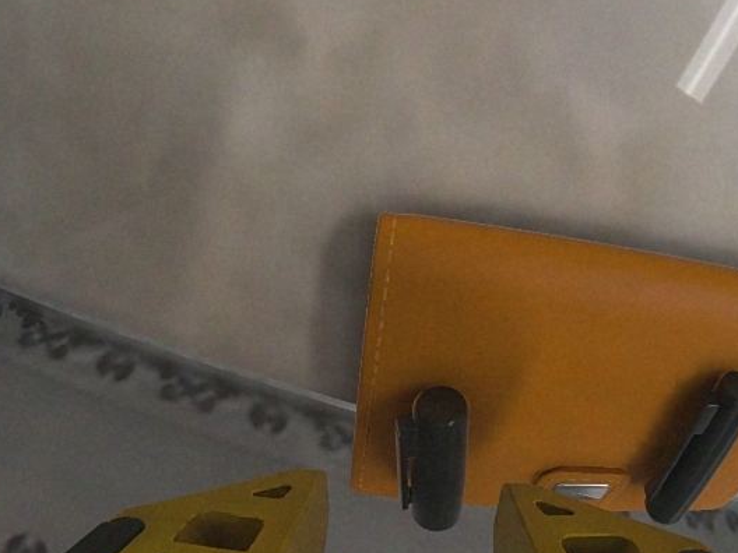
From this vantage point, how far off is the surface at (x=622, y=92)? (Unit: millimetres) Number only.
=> 77
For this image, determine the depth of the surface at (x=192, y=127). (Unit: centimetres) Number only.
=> 8.8
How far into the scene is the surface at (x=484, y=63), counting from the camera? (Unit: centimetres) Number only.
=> 7.7
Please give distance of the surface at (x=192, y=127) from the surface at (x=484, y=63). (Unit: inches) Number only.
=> 1.9
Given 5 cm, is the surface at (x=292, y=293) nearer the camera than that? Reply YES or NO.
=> NO
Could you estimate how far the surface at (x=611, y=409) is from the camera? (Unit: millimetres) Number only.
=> 97
